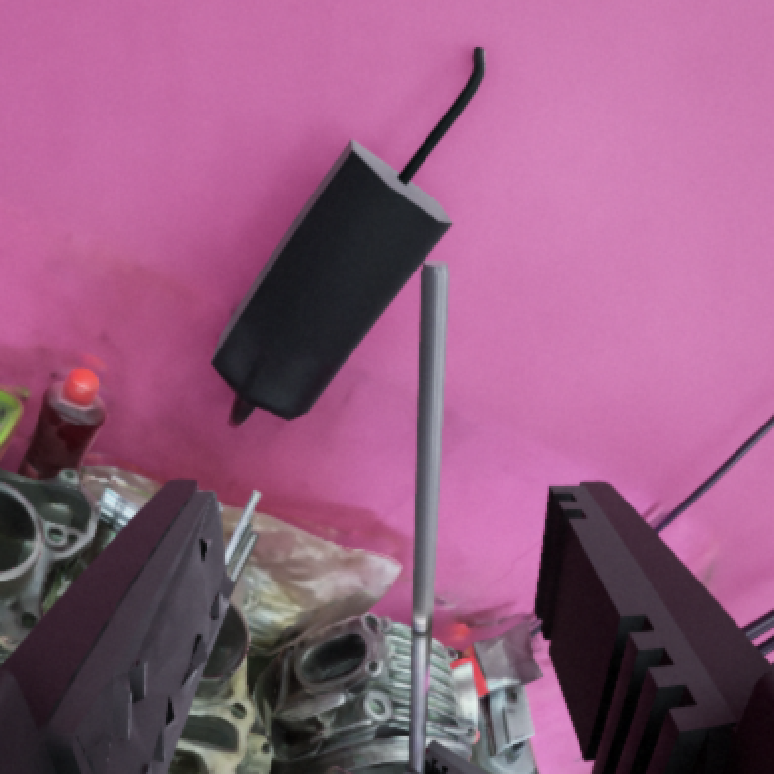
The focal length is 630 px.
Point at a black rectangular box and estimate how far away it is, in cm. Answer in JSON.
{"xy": [362, 224], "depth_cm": 26.4}
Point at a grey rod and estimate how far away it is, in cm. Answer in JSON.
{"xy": [435, 273], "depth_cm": 9.6}
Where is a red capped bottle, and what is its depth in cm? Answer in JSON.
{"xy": [48, 453], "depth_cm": 32.5}
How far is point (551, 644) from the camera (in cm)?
6.2
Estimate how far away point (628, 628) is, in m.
0.043
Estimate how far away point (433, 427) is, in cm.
11.0
